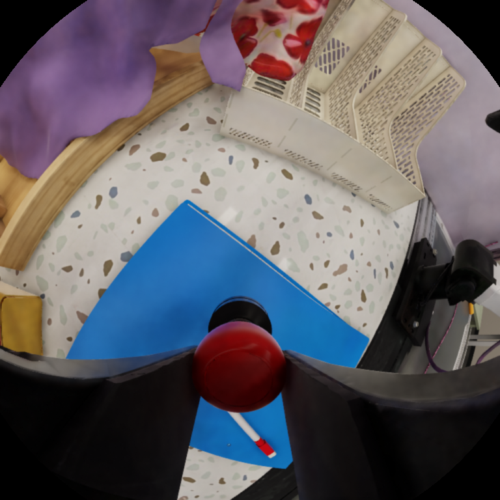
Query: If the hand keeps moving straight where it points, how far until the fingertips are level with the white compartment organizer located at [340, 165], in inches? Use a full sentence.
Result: Along where the gripper points, the separation between its tips and the white compartment organizer located at [340, 165] is 8.7 inches.
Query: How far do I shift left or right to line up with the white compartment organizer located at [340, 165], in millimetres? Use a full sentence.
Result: The lateral shift required before the jaws line up with the white compartment organizer located at [340, 165] is 132 millimetres right.
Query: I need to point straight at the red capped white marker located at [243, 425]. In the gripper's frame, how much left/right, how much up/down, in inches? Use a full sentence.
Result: To line the gripper up with the red capped white marker located at [243, 425] in its own frame, it should move 0.1 inches left and 6.8 inches down.
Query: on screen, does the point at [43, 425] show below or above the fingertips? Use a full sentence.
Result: The point at [43, 425] appears below the fingertips in the picture.
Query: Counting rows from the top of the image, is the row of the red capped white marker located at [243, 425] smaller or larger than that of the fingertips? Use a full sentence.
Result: The row number is larger for the red capped white marker located at [243, 425].
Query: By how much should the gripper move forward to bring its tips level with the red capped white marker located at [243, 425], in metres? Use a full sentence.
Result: Only counting the approach direction, the red capped white marker located at [243, 425] is forward of the fingertip plane by 0.022 metres.
